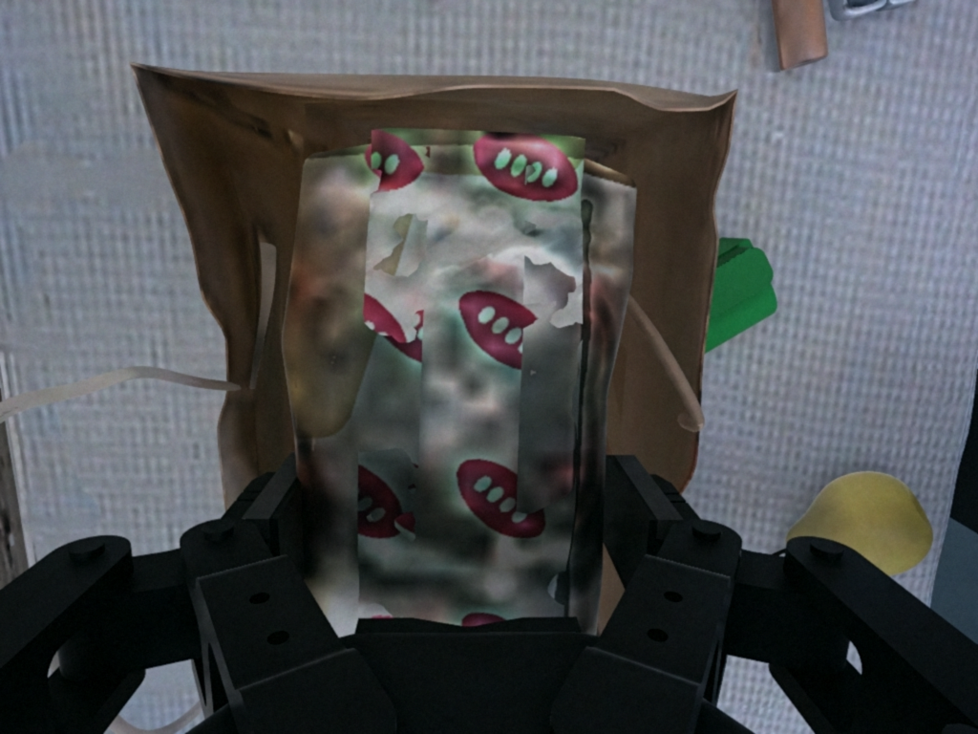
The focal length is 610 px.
(1) How far is the fingertip position from the brown wooden stick? I need it in meters. Roughly is fine. Format: JSON
Solution: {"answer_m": 0.39}
